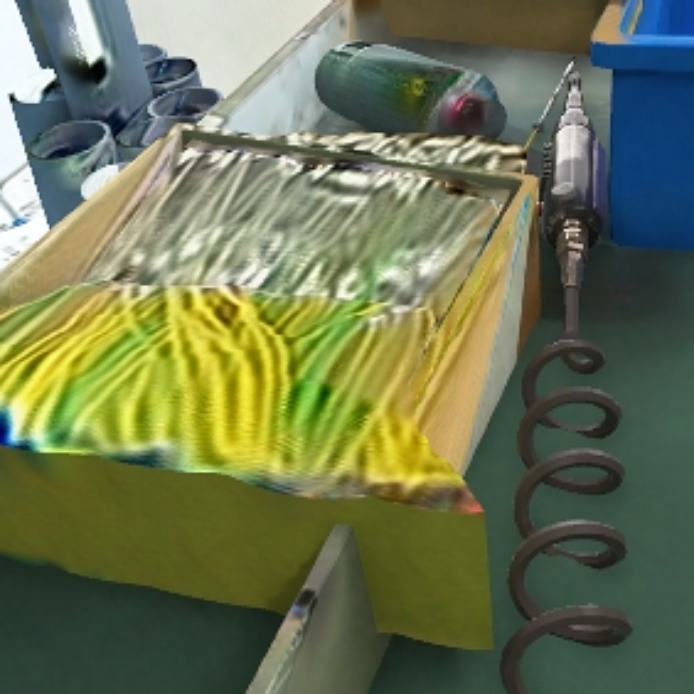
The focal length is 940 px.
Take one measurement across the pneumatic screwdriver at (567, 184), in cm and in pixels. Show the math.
Actual span ≈ 4.4 cm
Endpoints: (542, 184), (605, 184)
Apparent span = 605 - 542 = 63 px
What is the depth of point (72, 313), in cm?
48.7
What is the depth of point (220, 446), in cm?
36.8
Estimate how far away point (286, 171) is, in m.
0.570
